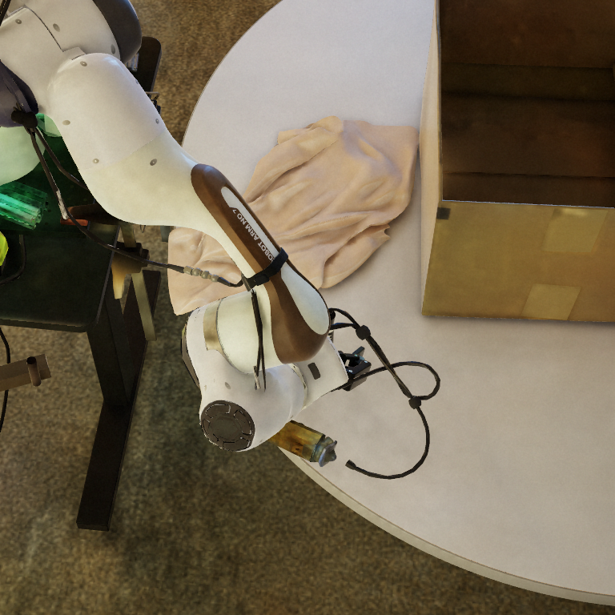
Would point <136, 110> be farther from the viewpoint than point <436, 555>? True or false?
=> false
Tell me the distance from the viewpoint to point <110, 597>. Give it in cm. No need to be exact.
=> around 229 cm
Give me the difference in range between point <407, 575> and point <539, 26>, the first being farther. Give it in cm. No need to be exact.
=> around 41 cm
How far back from the lens is point <581, 22>? Give it in cm. No need to be exact.
=> around 190 cm
